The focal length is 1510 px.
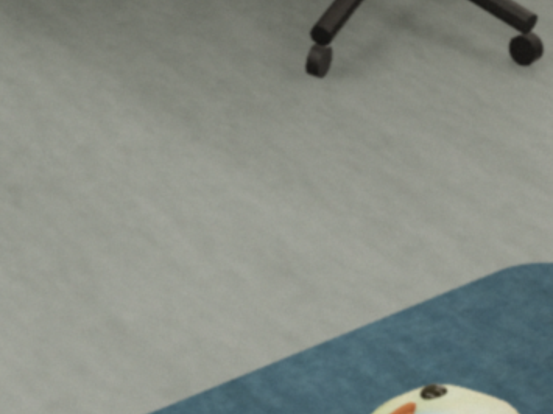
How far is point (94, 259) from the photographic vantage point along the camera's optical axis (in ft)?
7.166

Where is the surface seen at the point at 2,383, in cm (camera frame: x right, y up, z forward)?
(-36.0, -23.2, 196.3)

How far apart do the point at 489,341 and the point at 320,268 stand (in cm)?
125.2

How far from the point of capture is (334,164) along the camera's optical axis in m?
2.403

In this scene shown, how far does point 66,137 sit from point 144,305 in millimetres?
445

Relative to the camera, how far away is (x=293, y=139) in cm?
245.6

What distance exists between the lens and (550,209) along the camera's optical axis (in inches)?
91.52

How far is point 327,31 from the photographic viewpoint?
2.564 metres

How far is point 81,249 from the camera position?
2201mm

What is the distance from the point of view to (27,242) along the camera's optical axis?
7.254 feet

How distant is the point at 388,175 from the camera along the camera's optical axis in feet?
7.820

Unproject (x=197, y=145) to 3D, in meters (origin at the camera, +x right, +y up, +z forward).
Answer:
(-0.128, 0.098, 2.432)

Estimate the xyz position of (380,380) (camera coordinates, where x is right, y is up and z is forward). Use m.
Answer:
(0.062, -0.104, 0.903)

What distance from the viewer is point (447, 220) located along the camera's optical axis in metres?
2.292
